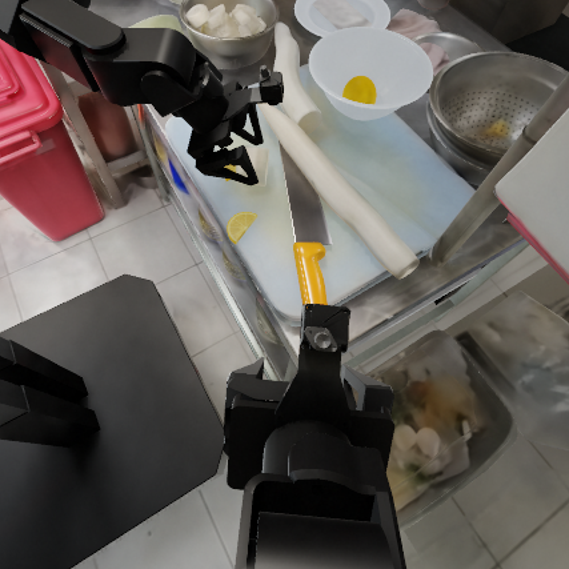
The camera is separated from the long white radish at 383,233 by 51.3 cm.
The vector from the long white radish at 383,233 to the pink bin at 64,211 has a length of 126.3 cm.
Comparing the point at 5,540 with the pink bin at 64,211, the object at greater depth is the pink bin at 64,211.
